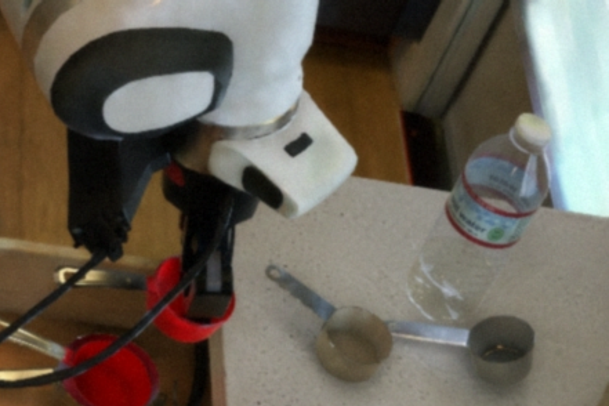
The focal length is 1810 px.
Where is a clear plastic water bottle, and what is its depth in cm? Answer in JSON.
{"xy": [488, 227], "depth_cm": 138.4}
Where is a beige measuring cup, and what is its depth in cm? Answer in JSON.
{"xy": [343, 355], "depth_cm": 138.9}
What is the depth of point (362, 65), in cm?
305.5
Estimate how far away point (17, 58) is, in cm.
284.9
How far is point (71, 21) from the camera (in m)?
1.028
